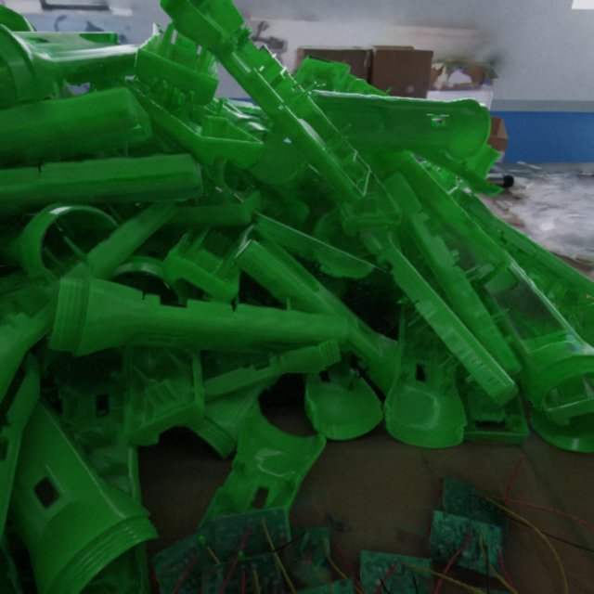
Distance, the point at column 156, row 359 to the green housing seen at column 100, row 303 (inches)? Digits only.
4.0
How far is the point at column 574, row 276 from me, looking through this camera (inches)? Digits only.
15.5
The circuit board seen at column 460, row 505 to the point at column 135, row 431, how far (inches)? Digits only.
7.2
